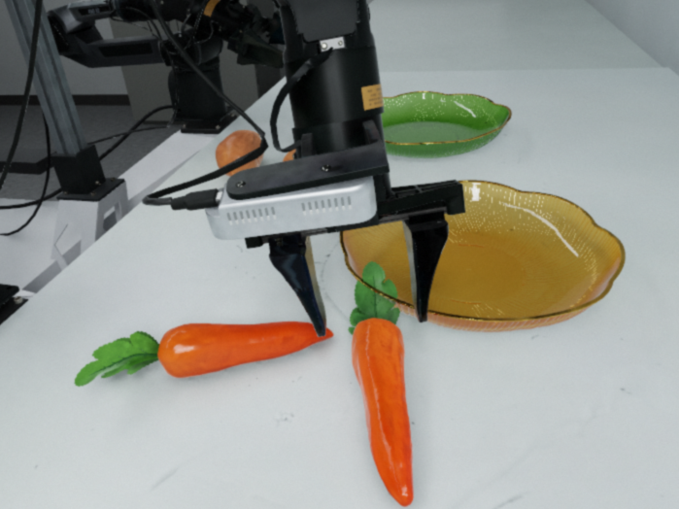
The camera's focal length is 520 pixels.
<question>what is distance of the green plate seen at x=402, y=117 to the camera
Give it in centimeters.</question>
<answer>Approximately 90.8 cm</answer>
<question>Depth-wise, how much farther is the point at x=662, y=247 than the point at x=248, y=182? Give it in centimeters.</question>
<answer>Approximately 27.9 cm</answer>
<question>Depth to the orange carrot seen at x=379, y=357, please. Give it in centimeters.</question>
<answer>Approximately 37.9 cm</answer>
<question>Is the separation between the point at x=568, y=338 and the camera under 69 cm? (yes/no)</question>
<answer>Yes</answer>
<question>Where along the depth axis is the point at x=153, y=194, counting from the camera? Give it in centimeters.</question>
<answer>Approximately 29.5 cm</answer>
